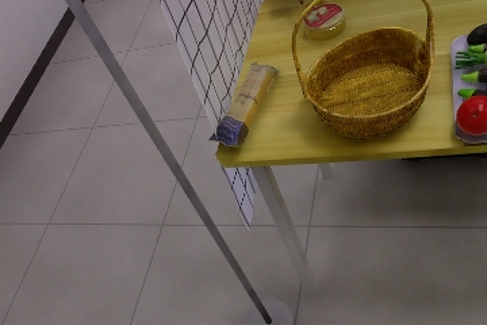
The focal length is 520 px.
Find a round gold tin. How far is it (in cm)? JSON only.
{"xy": [341, 27], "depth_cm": 126.9}
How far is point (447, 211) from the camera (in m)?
1.701
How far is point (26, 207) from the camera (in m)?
2.531
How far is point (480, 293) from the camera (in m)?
1.514
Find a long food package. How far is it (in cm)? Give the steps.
Pixel: (244, 115)
Edge pixels: (234, 100), (258, 112)
Size in the image = sqrt((258 - 234)**2 + (112 - 100)**2) = 27 px
Real size ~ 6.2 cm
Distance = focal length * real size / size in the image = 520 * 6.2 / 27 = 119.4 cm
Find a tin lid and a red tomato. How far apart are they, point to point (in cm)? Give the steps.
Tin lid: pixel (322, 16), depth ~ 127.9 cm
Red tomato: pixel (478, 107), depth ~ 91.2 cm
Difference across the image ~ 33.8 cm
Depth difference = 127.9 - 91.2 = 36.7 cm
Total distance = sqrt(difference across the image**2 + depth difference**2) = sqrt(33.8**2 + 36.7**2) = 49.9 cm
